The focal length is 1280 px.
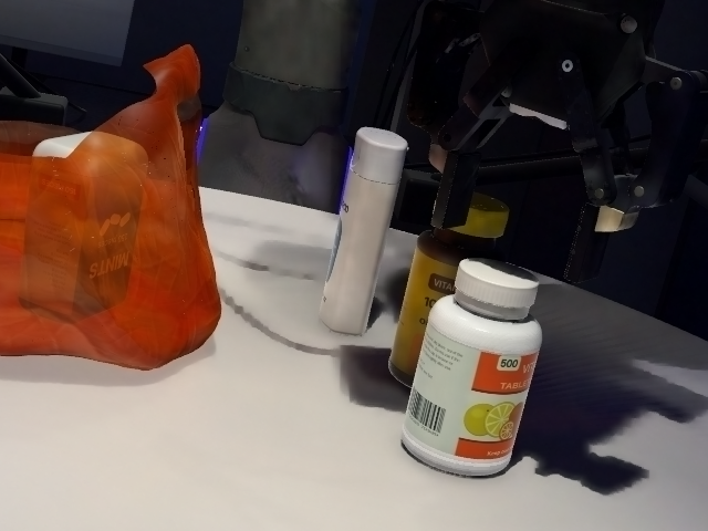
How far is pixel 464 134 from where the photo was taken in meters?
0.599

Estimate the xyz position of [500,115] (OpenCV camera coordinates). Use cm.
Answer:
(6.9, -7.1, 60.5)

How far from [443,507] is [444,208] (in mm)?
141

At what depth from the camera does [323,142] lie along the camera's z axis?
1206 mm

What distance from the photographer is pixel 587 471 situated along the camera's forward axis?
652 millimetres

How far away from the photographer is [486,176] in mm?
1526

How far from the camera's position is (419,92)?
611 mm

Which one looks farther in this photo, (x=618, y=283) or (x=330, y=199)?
(x=618, y=283)

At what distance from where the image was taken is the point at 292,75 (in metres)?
1.169

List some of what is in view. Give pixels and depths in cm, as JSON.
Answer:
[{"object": "white shampoo bottle", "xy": [353, 308], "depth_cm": 75.8}, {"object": "orange plastic bag", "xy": [17, 280], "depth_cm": 58.5}]

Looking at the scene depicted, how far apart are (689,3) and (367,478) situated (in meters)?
1.981

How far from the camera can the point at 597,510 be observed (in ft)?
2.008

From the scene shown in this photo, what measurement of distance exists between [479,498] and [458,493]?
0.033ft

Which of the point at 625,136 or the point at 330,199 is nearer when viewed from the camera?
the point at 625,136

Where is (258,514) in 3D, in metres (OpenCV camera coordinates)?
(-0.041, 0.106, 0.541)

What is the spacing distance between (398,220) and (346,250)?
820mm

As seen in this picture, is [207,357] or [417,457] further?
[207,357]

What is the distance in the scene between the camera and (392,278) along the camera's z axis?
34.98 inches
